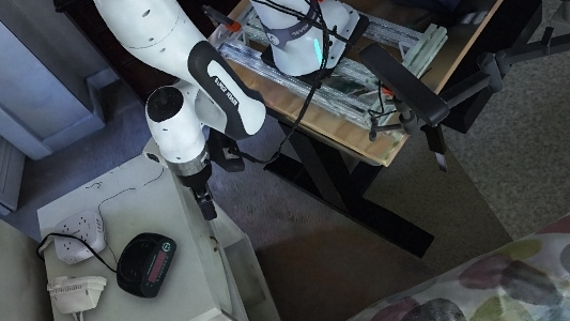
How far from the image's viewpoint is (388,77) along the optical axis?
88.5cm

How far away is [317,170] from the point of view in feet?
5.66

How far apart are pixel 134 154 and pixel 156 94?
4.609 ft

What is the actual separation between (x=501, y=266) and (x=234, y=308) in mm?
621

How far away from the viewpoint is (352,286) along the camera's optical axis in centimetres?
193.0

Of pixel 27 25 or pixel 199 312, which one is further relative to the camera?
pixel 27 25

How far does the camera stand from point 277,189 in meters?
2.18

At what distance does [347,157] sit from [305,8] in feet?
3.12

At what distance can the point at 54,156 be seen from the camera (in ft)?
8.46

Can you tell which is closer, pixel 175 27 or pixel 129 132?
pixel 175 27

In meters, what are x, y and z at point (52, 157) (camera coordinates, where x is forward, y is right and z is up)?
(2.578, -0.963, 0.011)

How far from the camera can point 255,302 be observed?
6.117 ft

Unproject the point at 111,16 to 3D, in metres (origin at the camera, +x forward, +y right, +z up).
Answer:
(0.881, -0.247, 0.205)

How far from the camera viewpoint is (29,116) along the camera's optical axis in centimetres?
241.1

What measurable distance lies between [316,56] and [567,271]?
0.72 meters

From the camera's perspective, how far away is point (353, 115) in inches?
53.19

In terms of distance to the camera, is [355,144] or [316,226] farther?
[316,226]
